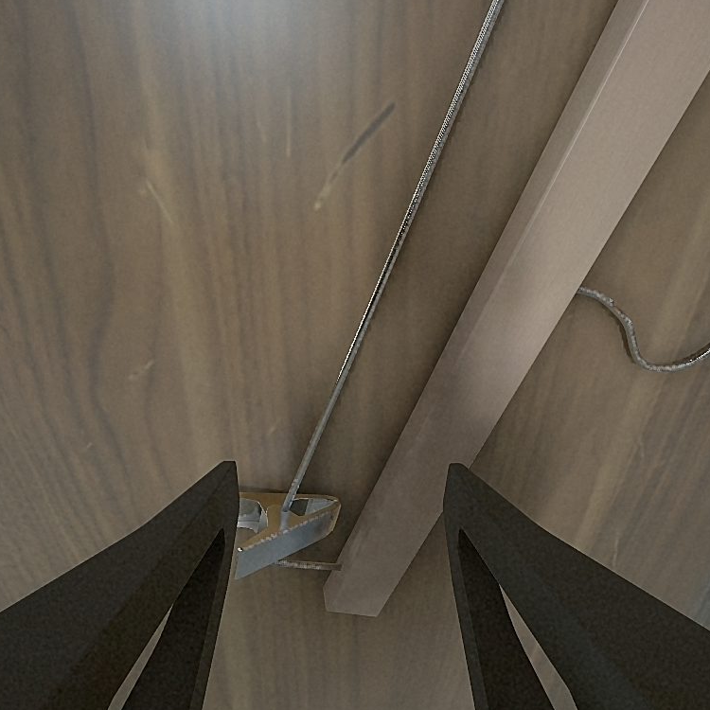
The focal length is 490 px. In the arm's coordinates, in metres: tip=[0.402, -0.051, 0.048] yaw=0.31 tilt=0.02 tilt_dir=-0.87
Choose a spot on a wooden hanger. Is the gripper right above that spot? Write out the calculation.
Wooden hanger: at (572, 170)
Where the gripper would land: (342, 341)
Gap right in the picture: about 0.064 m
Gap up in the picture: about 0.065 m
Picture right, in the arm's axes = (cos(yaw), sin(yaw)) = (cos(0.31), sin(0.31)) = (0.952, 0.305)
Picture up, in the arm's axes = (-sin(yaw), cos(yaw)) = (-0.305, 0.952)
Move = gap right * picture right + gap up * picture up = 0.064 * (0.952, 0.305) + 0.065 * (-0.305, 0.952) = (0.041, 0.081) m
New position = tip + move = (0.402, -0.051) + (0.041, 0.081) = (0.443, 0.030) m
Distance to move = sqrt(0.041^2 + 0.081^2) = 0.091 m
Lined up (within 0.02 m)? 0.091 >= 0.02, so no
